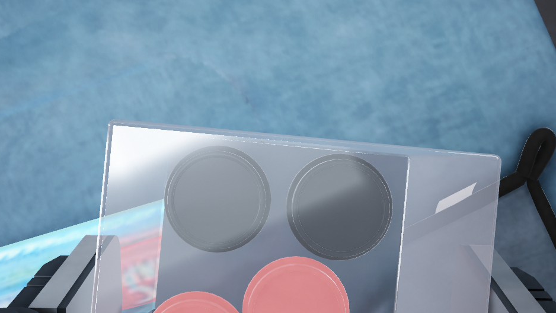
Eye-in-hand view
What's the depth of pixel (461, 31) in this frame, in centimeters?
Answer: 31.4 centimeters
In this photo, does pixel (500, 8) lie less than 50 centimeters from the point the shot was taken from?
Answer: yes
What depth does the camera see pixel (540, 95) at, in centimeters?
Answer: 31.2 centimeters
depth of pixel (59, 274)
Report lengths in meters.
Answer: 0.124 meters
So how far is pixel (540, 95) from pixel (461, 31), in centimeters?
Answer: 4.9 centimeters
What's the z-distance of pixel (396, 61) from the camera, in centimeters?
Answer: 31.7 centimeters
